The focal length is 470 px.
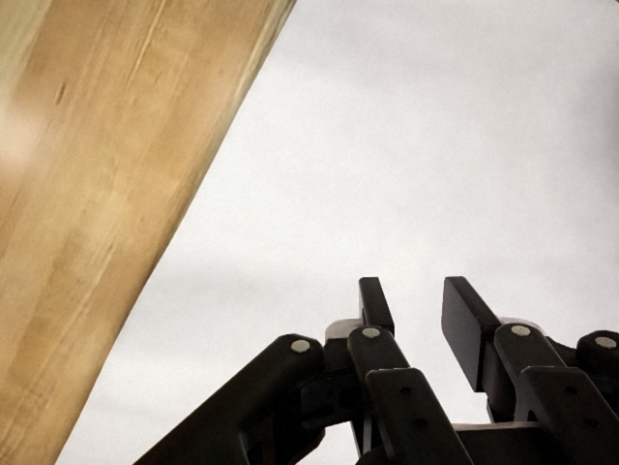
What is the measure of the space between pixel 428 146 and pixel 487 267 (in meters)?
0.08

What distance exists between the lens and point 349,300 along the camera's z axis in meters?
0.26

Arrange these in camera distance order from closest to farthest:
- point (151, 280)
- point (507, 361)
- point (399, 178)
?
point (507, 361) → point (151, 280) → point (399, 178)

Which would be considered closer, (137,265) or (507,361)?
(507,361)

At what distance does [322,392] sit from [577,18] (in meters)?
0.26

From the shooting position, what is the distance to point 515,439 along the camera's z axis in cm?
8.8

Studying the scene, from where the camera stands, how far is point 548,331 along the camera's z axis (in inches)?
10.77

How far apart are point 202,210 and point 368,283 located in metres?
0.12

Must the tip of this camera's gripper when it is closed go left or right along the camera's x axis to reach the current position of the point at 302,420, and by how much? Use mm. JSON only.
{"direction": "left", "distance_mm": 38}

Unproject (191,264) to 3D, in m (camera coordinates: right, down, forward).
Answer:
(-0.063, 0.017, 0.249)

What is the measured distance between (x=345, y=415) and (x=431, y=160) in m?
0.18

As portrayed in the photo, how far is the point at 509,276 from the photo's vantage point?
0.27 m

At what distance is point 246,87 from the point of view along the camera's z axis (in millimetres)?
259

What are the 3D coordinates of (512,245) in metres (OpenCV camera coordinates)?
(0.117, 0.008, 0.270)

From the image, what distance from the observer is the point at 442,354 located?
0.879ft

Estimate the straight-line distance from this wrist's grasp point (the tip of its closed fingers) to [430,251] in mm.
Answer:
109

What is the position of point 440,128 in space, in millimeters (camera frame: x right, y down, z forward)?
(75, -59, 266)

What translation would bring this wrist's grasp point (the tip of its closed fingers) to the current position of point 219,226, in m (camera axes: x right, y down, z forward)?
(-0.084, -0.028, 0.084)

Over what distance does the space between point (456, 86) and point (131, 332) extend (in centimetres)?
22.3

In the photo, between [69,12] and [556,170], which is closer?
[69,12]

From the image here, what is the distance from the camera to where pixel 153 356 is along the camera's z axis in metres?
0.25

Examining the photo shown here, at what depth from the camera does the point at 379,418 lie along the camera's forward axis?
0.286ft

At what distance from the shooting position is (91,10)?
0.819 feet

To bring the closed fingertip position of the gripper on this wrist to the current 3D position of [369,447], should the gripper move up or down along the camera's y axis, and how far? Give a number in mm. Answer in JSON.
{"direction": "down", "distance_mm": 20}

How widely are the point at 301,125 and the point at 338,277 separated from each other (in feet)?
0.28

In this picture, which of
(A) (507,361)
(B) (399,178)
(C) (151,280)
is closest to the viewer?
(A) (507,361)

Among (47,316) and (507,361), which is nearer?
(507,361)
